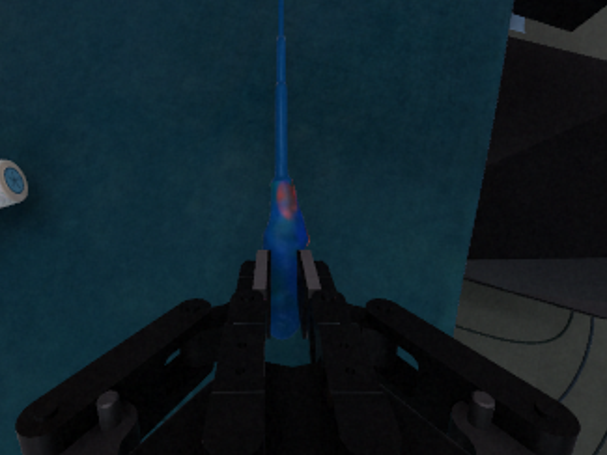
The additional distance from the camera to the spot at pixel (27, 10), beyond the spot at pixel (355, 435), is 7 inches.
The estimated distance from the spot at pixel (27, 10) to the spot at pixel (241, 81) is 7 inches.
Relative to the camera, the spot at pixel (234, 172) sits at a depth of 10 inches.
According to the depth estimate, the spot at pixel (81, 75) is 10 inches from the camera.
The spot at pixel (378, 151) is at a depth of 11 inches.
